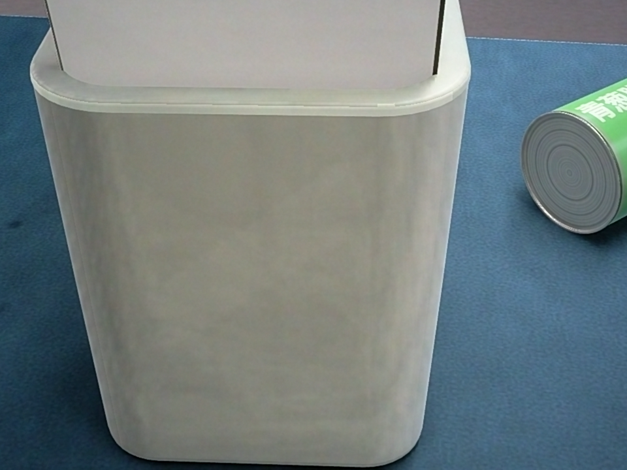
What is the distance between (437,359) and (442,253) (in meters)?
0.115

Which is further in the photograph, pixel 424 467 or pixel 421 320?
pixel 424 467

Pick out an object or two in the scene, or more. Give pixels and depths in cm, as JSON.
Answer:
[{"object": "green snack can", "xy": [571, 160], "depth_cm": 52.5}]

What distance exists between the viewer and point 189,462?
415mm

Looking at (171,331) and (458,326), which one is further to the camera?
(458,326)

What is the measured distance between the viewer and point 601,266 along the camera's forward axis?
51.9 centimetres

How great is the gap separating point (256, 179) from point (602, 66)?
438 mm

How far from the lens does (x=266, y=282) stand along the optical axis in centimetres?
35.2

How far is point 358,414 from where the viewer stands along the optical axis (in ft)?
1.281

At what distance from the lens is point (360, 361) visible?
0.373 metres

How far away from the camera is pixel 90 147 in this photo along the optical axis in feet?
1.054

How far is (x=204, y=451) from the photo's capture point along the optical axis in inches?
16.05

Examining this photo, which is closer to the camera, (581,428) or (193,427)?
(193,427)

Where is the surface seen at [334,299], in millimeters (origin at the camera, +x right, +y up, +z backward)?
(7, -22, -355)

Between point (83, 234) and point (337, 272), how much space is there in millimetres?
87

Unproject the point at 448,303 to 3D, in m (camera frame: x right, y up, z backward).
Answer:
(0.065, -0.033, -0.496)

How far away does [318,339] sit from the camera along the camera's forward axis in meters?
0.367

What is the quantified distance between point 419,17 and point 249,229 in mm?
88
